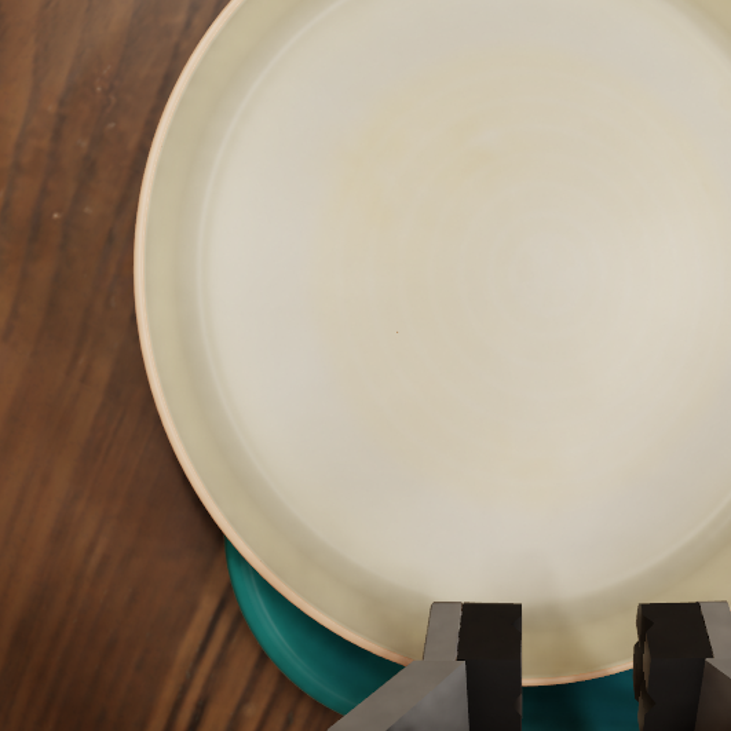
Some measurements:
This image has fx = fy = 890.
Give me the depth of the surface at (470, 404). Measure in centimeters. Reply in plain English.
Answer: It's roughly 19.9 cm from the lens.
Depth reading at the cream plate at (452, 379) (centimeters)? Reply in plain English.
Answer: 19.8 cm.
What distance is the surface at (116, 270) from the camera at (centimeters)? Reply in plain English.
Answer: Close to 20.7 cm.
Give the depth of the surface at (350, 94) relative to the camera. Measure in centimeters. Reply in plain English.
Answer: I'd estimate 19.1 cm.
